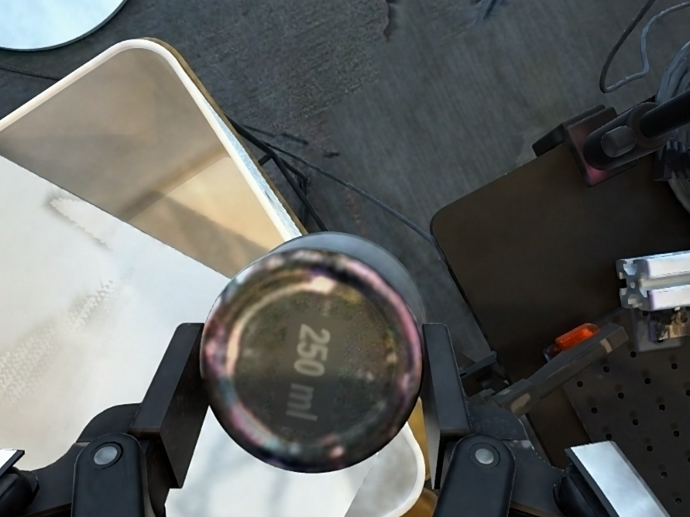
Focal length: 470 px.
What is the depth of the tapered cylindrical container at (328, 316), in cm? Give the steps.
Real size ≈ 5.4 cm
Edge pixels: (201, 340), (424, 362)
Size in the image = √((424 - 201)² + (362 - 340)²) = 224 px
Depth = focal length · real size / size in the image = 470 · 5.4 / 224 = 11.3 cm
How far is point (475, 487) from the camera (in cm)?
8.3
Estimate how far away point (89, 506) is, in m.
0.080
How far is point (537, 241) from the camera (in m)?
0.394
